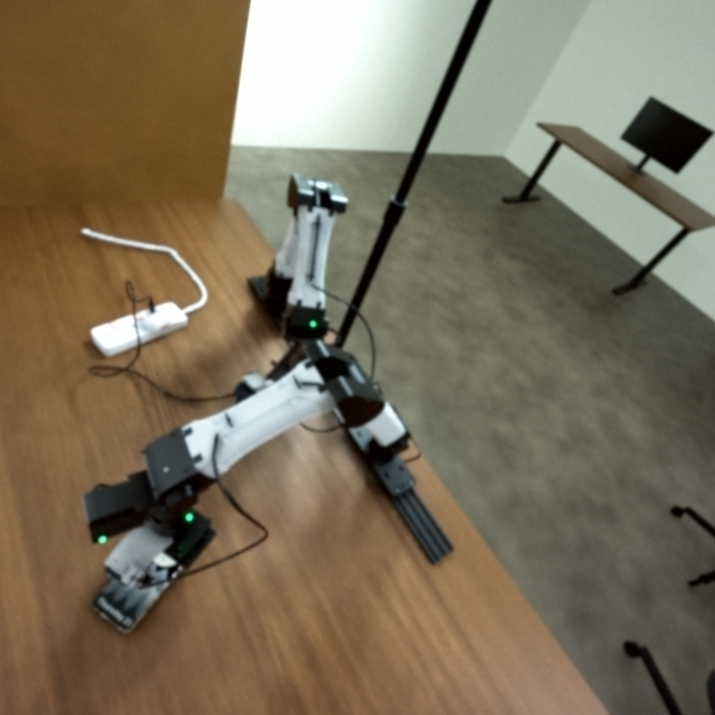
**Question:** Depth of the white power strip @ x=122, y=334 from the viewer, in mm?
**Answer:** approx. 919 millimetres

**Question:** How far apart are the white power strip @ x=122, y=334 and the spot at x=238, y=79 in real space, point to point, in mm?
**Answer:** approx. 785 millimetres

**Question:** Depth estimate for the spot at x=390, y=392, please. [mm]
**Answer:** approx. 2123 millimetres

